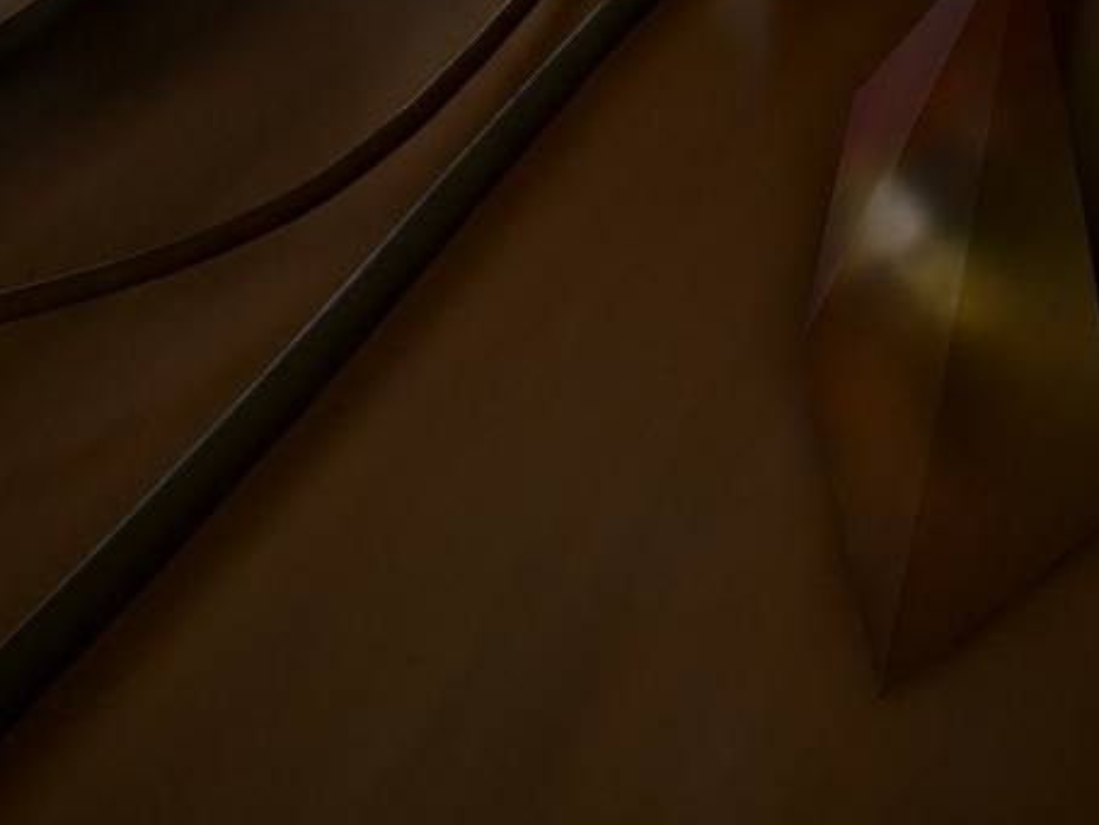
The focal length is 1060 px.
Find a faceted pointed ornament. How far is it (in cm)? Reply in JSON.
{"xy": [938, 218], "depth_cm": 8.4}
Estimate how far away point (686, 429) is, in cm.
8.6
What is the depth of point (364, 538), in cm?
8.4
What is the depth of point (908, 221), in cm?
8.6
